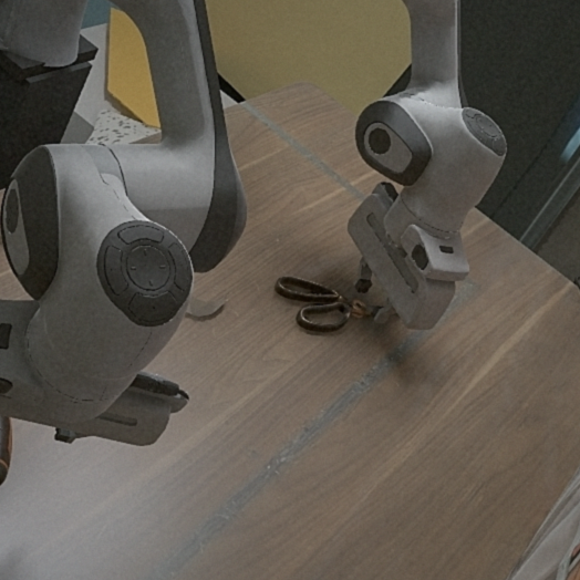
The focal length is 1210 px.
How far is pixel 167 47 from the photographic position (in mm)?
905

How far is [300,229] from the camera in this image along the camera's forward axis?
1.692 m

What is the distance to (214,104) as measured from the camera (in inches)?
35.96

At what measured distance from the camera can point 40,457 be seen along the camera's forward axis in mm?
1158

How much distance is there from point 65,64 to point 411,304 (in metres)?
0.610

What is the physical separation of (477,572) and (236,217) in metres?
0.601

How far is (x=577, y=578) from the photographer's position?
97.5 centimetres

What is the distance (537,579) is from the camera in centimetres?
109.9

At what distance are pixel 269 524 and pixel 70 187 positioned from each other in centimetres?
51.6

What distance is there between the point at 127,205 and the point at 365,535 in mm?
583

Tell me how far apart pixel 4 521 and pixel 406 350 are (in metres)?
0.661

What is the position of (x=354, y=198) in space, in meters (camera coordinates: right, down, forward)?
(0.098, -0.138, 1.831)

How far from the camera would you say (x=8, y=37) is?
5.409 feet

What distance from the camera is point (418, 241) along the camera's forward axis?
4.857 ft

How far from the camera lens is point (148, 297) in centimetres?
79.8

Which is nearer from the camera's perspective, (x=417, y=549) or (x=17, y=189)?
(x=17, y=189)

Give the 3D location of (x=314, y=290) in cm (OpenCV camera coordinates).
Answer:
(3.3, 0.1, 158.1)

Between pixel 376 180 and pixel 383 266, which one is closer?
pixel 383 266

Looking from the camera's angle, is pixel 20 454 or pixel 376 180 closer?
pixel 20 454

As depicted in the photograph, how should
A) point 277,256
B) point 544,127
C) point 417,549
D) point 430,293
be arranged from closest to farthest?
1. point 417,549
2. point 430,293
3. point 277,256
4. point 544,127

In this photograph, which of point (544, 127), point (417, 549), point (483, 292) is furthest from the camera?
point (544, 127)

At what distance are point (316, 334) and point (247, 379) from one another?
15.9 cm

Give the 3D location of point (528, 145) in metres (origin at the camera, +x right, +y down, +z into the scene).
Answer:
(0.615, -0.373, 3.135)
